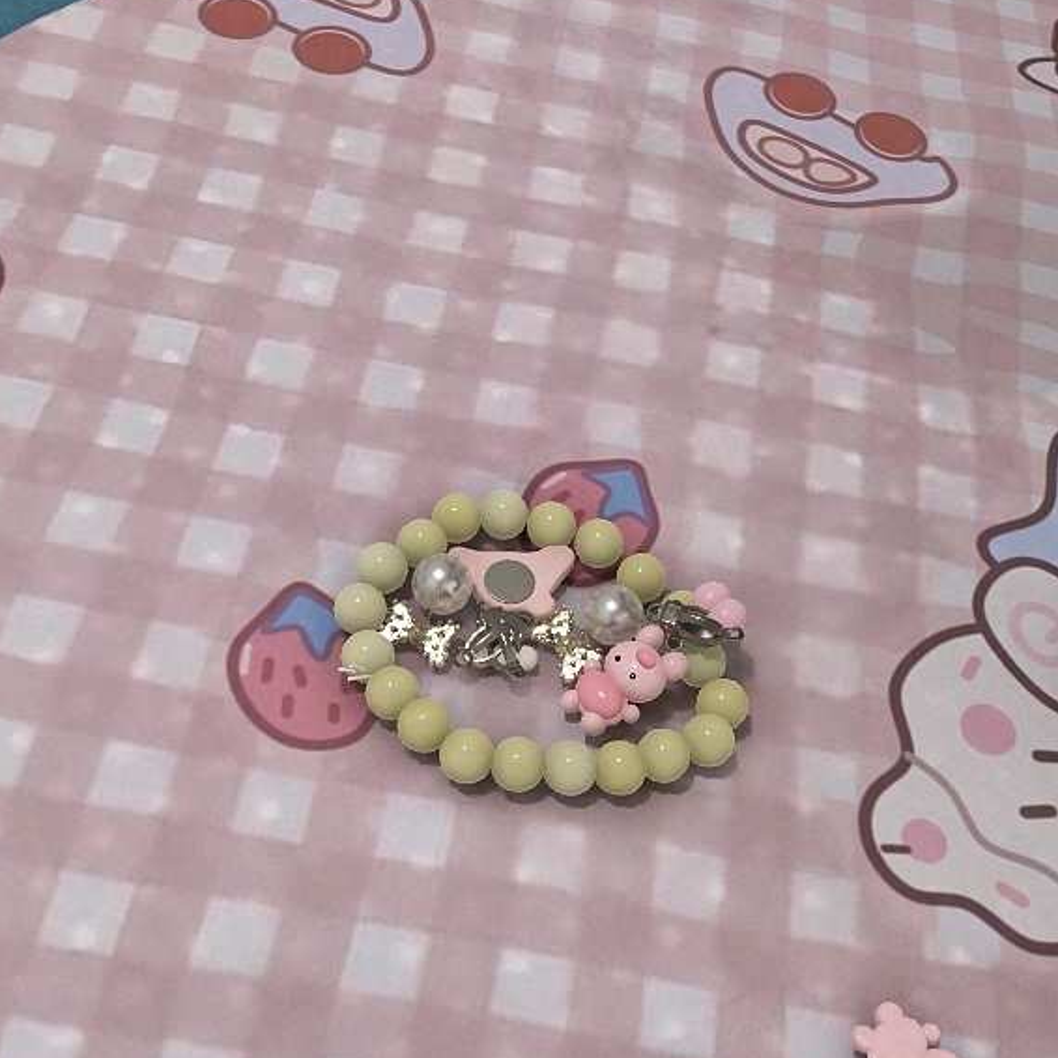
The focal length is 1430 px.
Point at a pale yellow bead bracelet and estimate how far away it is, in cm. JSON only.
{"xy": [657, 763], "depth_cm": 25.4}
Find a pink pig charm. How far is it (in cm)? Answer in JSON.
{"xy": [634, 666], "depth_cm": 25.9}
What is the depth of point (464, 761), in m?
0.25
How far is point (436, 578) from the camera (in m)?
0.27
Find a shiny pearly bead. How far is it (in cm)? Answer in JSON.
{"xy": [615, 602], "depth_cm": 26.8}
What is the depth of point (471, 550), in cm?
27.8
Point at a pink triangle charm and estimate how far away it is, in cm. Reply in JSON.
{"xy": [503, 606], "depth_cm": 27.2}
